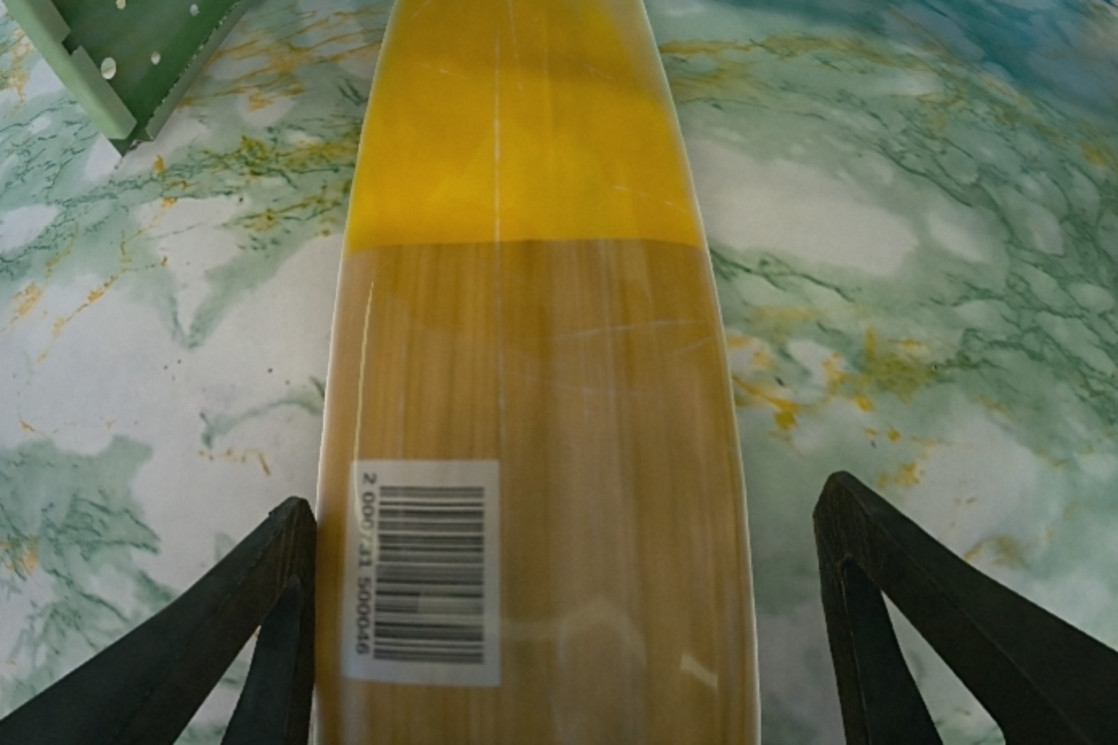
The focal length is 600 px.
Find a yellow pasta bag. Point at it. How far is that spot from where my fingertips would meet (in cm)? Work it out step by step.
Where the fingertips would meet: at (570, 526), depth ~ 9.8 cm
Yellow pasta bag: at (486, 642), depth ~ 8.5 cm
Ahead = object depth - fingertip depth = 8.5 - 9.8 = -1.3 cm
Right of the fingertips ~ -1.4 cm
Down from the fingertips ~ 1.6 cm
Total distance = sqrt(ahead**2 + right**2 + down**2) = sqrt((-1.3)**2 + (-1.4)**2 + 1.6**2) = 2.5 cm
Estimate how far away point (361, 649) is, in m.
0.08
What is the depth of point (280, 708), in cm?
7.7
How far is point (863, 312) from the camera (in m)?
0.15
